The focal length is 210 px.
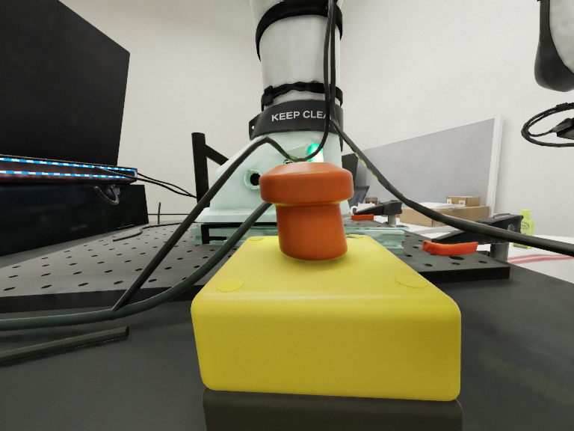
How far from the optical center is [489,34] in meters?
1.13

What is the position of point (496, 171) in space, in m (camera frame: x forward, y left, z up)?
(1.116, -1.120, 0.233)

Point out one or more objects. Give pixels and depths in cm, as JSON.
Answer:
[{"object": "stop button", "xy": [259, 320], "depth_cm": 5.4}]

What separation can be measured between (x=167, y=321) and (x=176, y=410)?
0.206 ft

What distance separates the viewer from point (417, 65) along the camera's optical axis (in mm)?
1509

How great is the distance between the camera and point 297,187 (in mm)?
69

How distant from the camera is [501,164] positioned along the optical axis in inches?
44.11

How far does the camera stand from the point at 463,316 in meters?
0.13

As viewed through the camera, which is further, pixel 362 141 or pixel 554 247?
pixel 362 141

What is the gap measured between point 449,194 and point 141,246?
5.342 feet

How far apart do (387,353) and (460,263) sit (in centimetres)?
18.2

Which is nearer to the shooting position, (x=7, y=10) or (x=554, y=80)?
(x=7, y=10)

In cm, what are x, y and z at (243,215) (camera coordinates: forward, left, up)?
(24.0, 5.0, 0.0)

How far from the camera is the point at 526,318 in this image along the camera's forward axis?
12.4 centimetres

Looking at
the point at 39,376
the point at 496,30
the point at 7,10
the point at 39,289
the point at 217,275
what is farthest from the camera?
the point at 496,30

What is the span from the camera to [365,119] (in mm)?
2017

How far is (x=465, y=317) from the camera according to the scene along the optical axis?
126 millimetres

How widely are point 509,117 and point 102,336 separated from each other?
1680 millimetres
